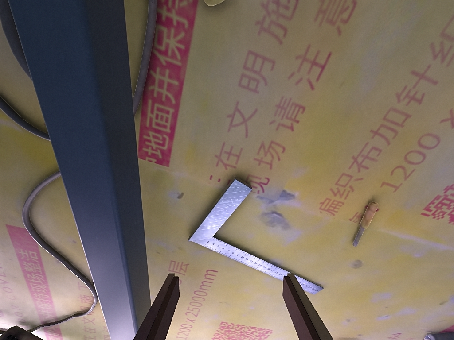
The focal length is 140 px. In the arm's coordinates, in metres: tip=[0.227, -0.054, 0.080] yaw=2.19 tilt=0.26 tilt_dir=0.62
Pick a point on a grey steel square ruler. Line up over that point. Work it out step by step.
Grey steel square ruler: at (228, 204)
Where the gripper would land: (228, 195)
Offset right in the image ≈ 0.000 m
Offset up in the image ≈ -0.016 m
Image right, in the arm's axes = (cos(yaw), sin(yaw)) = (cos(2.19), sin(2.19)) = (-0.580, 0.814)
Image up, in the arm's axes = (-sin(yaw), cos(yaw)) = (-0.814, -0.580)
Move = offset right * image right + offset up * image up = 0.000 * (-0.580, 0.814) + (-0.016) * (-0.814, -0.580) = (0.013, 0.009) m
Target = tip + move = (0.227, -0.054) + (0.013, 0.009) = (0.240, -0.045) m
Distance to move = sqrt(0.013^2 + 0.009^2) = 0.016 m
Already lined up (within 0.02 m)? 0.016 < 0.02, so yes
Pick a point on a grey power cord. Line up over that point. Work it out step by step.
Grey power cord: at (47, 180)
Where the gripper would land: (228, 195)
Offset right in the image ≈ -0.243 m
Offset up in the image ≈ 0.020 m
Image right, in the arm's axes = (cos(yaw), sin(yaw)) = (cos(2.19), sin(2.19)) = (-0.580, 0.814)
Image up, in the arm's axes = (-sin(yaw), cos(yaw)) = (-0.814, -0.580)
Move = offset right * image right + offset up * image up = -0.243 * (-0.580, 0.814) + 0.020 * (-0.814, -0.580) = (0.125, -0.209) m
Target = tip + move = (0.227, -0.054) + (0.125, -0.209) = (0.352, -0.263) m
Distance to move = sqrt(0.125^2 + (-0.209)^2) = 0.244 m
Already lined up (within 0.02 m)? 0.244 >= 0.02, so no
